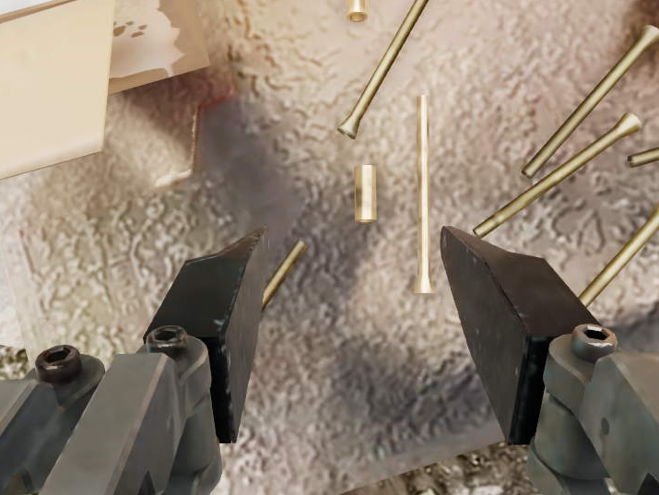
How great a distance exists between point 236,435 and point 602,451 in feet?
0.17

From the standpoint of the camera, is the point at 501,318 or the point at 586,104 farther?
the point at 586,104

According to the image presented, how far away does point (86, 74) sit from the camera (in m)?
0.14

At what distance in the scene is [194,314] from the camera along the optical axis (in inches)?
3.26

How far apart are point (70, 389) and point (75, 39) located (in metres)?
0.11

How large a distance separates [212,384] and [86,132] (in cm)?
9.0

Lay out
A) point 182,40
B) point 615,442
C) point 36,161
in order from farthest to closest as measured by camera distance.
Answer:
point 182,40
point 36,161
point 615,442

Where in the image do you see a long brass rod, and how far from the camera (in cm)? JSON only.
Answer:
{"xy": [534, 192], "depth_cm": 19.9}

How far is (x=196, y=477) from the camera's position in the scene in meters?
0.07

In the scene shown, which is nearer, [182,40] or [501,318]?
[501,318]

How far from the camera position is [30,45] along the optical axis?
0.463ft

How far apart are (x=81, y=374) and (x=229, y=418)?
2.5 cm

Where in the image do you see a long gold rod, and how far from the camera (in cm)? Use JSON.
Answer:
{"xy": [422, 159], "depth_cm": 20.4}

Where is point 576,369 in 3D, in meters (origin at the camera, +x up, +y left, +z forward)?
(-0.015, -0.031, 0.068)

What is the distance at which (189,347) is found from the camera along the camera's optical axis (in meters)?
0.07

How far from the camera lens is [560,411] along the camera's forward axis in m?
0.07

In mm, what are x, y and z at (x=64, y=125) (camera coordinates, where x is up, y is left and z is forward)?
(32, 70, 140)

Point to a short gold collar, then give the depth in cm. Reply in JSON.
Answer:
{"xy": [363, 180], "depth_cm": 20.2}

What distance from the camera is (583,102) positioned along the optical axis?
0.662 ft

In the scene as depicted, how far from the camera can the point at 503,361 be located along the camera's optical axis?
3.41 inches
